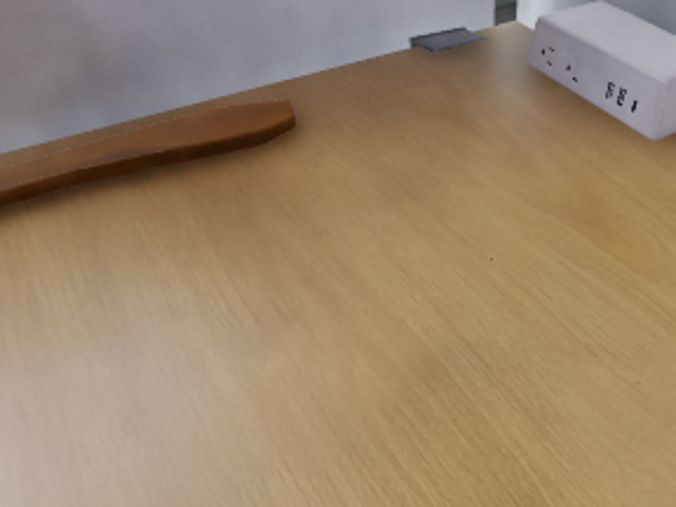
Prompt: Looking at this photo, is the white power outlet box at 592,43 farther from the camera than pixel 663,233?
[A] No [B] Yes
Response: [B]

Prompt: How far off is pixel 437,456 from whoever took this picture?
[A] 30 cm [B] 15 cm
Response: [A]

Prompt: Is the brown wooden utensil at 266,116 more in the foreground than pixel 426,418?
[A] No [B] Yes
Response: [A]

Prompt: Give the depth of pixel 409,240 relative to the camera.
[A] 44 cm [B] 96 cm
Response: [A]

Prompt: How much distance separates the camera from pixel 90,289?
[A] 45 cm [B] 96 cm
Response: [A]

